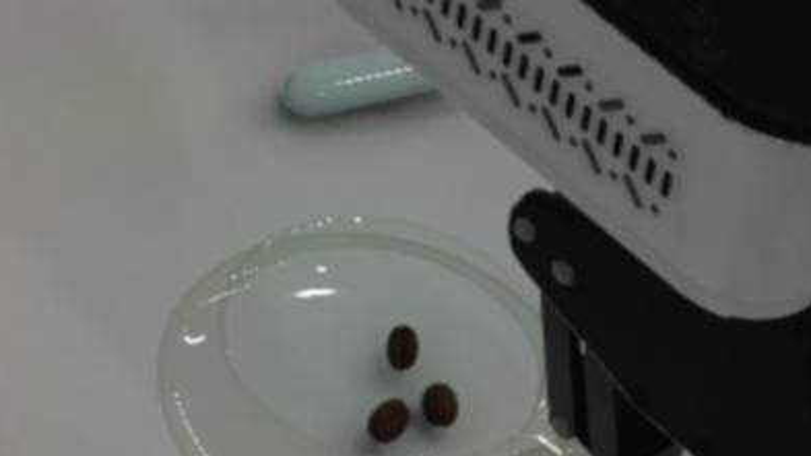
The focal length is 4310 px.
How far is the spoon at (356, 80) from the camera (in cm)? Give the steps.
Real size ≈ 1.1 cm
Edges: (351, 56), (361, 105)
Size in the image = √((361 - 351)² + (105 - 56)²) = 50 px
Distance from the camera = focal length · real size / size in the image = 4310 · 1.1 / 50 = 94.8 cm
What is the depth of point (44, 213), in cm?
93.6
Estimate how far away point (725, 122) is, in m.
0.56
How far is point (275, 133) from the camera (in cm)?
96.5
